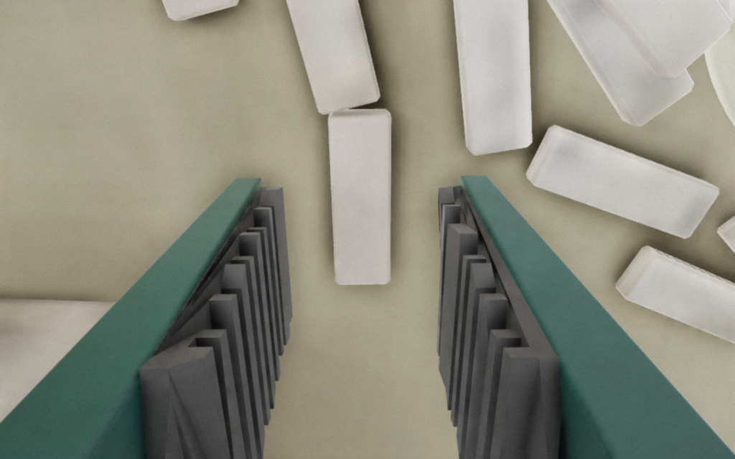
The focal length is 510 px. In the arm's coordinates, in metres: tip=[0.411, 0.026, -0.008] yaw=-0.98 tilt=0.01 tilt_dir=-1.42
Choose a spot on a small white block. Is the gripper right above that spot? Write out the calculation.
Small white block: pixel (359, 159)
Spot straight below the gripper: (361, 224)
Gap right in the image: about 0.001 m
Gap up in the image: about 0.012 m
Image right, in the arm's axes = (cos(yaw), sin(yaw)) = (cos(-0.98), sin(-0.98)) = (0.557, -0.830)
Image up, in the arm's axes = (-sin(yaw), cos(yaw)) = (0.830, 0.557)
Move = gap right * image right + gap up * image up = 0.001 * (0.557, -0.830) + 0.012 * (0.830, 0.557) = (0.011, 0.006) m
New position = tip + move = (0.411, 0.026) + (0.011, 0.006) = (0.422, 0.032) m
Length of the move = sqrt(0.011^2 + 0.006^2) = 0.013 m
Lined up (within 0.02 m)? 0.013 < 0.02, so yes
